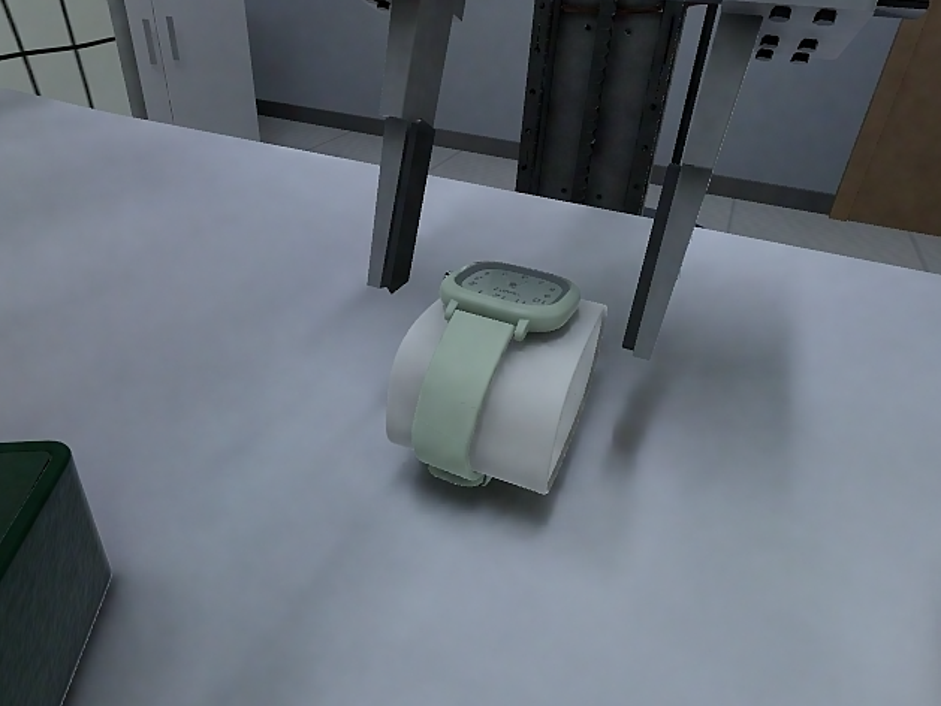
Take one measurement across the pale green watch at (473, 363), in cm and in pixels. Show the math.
Actual size: about 6.1 cm
Opposite edges: (424, 461), (523, 266)
Size in the image = sqrt((523 - 424)^2 + (461 - 266)^2) = 219 px
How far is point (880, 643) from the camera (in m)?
0.138
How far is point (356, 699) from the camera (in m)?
0.124
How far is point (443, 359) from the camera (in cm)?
14.8
